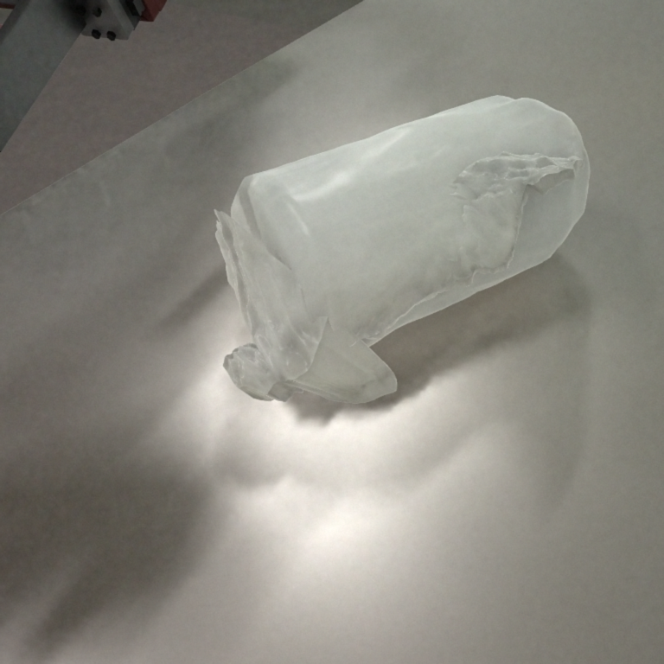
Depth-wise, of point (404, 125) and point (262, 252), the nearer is point (262, 252).
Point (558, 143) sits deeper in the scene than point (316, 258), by 5.1 cm.
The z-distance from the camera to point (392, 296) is 30.9 cm.
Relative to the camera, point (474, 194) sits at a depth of 31.3 cm.
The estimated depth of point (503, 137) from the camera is 33.0 cm.
